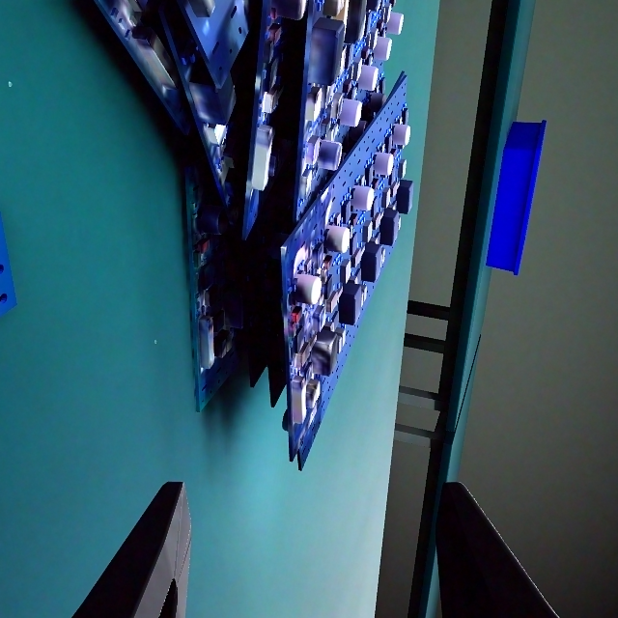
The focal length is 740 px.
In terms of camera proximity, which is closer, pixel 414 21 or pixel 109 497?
pixel 109 497

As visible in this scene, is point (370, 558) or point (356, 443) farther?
point (370, 558)

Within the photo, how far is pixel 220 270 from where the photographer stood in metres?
0.295

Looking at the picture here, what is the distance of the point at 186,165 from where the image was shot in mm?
256

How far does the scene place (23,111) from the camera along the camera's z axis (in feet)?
0.565

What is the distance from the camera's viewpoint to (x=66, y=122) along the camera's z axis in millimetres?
188

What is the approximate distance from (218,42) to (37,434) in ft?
0.379

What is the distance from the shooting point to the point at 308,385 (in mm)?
305

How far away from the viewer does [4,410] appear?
18.5 cm

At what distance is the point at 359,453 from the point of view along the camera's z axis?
69.8 cm

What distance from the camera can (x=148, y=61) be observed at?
198mm

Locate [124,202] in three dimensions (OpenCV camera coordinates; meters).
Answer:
(-0.056, -0.032, 0.221)

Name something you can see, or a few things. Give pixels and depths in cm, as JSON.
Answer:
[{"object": "circuit board", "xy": [364, 240], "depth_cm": 35.7}]

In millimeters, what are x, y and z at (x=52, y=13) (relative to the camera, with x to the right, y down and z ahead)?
(-61, -71, 176)

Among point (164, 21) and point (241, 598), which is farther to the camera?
point (241, 598)

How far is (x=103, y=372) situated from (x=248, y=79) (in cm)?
10.9

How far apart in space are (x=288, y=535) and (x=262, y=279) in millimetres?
257

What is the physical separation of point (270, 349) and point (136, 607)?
0.223 m
